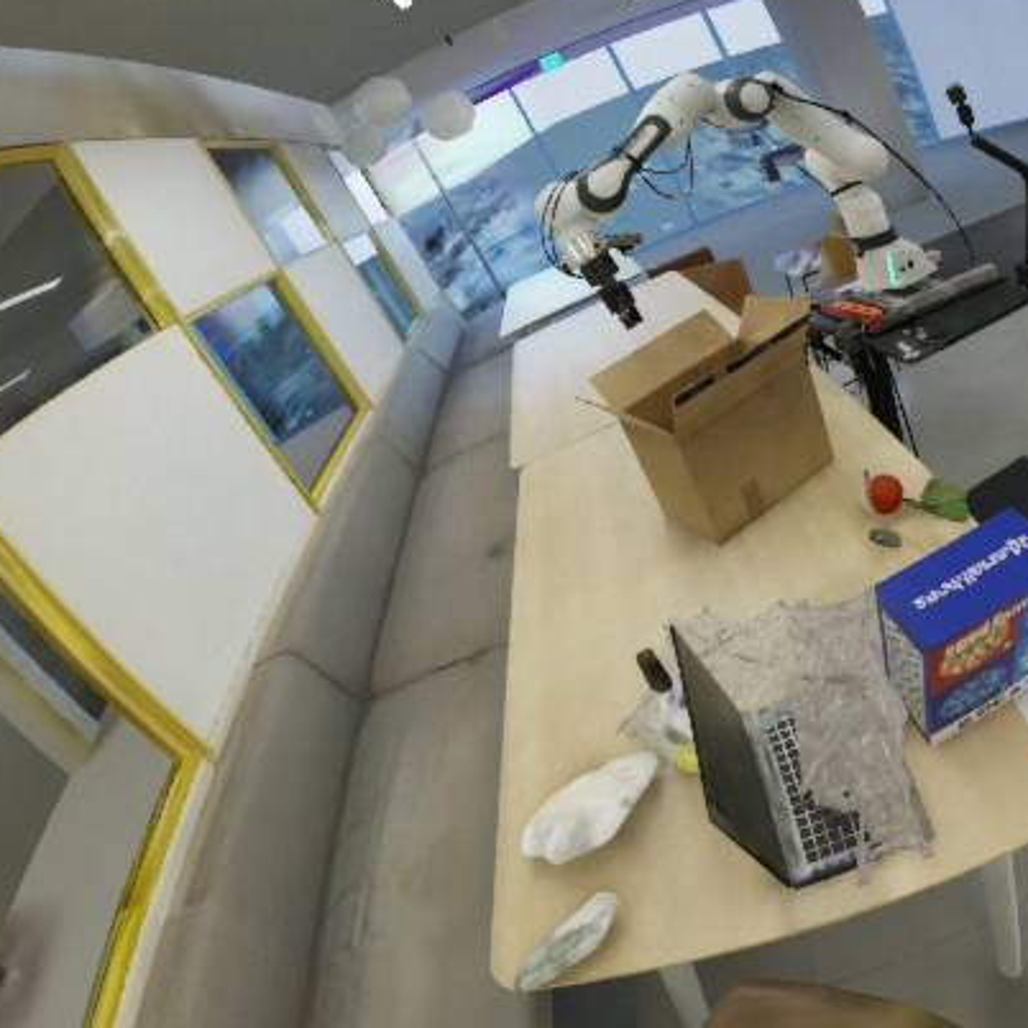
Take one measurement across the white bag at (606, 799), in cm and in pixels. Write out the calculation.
True size ≈ 22.5 cm
Edge pixels: (524, 855), (656, 766)
Apparent size = √((656 - 524)² + (855 - 766)²) = 159 px
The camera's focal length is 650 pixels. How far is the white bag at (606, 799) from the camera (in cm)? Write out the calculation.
Depth = focal length × true size / apparent size = 650 × 22.5 / 159 = 92.0 cm
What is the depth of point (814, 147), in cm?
115.1
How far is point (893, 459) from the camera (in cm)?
115.4
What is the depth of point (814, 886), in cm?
66.3
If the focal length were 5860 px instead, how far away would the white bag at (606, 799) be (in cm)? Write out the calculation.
Depth = focal length × true size / apparent size = 5860 × 22.5 / 159 = 829.2 cm
